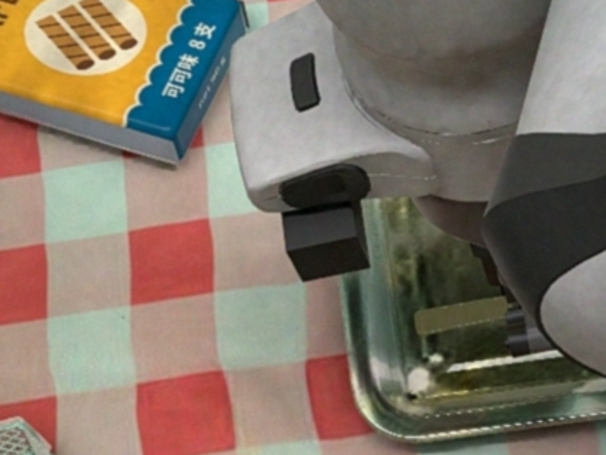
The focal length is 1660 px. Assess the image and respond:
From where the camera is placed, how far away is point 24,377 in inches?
30.69

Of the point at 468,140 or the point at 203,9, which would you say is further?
the point at 203,9

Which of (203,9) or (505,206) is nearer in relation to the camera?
(505,206)

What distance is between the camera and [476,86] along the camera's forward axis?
502 mm

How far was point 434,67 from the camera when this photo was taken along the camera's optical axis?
491 mm

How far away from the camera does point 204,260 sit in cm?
79.9

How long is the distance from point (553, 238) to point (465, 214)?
0.598 feet

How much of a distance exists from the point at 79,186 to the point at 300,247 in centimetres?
28.3

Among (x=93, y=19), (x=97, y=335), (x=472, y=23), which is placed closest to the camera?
(x=472, y=23)

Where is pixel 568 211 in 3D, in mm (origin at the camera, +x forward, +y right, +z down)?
(394, 63, -4)

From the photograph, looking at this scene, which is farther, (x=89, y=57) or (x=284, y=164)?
(x=89, y=57)

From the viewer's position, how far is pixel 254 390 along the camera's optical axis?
0.764 meters

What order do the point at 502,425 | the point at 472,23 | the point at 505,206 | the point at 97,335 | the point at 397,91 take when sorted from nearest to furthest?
the point at 505,206 < the point at 472,23 < the point at 397,91 < the point at 502,425 < the point at 97,335

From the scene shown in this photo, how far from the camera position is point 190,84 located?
2.667 ft

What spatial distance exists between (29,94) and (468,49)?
39.0 cm

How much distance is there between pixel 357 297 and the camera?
76.1cm

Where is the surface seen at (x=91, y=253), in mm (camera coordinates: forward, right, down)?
(808, -103, 13)

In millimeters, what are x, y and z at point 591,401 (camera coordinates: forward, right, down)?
(724, 127, 76)

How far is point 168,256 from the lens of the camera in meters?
0.802

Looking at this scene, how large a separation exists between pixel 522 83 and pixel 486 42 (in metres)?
0.034

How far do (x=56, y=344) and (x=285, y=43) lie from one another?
0.268 m

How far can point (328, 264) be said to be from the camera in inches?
22.86

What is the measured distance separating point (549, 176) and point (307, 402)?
0.375 m
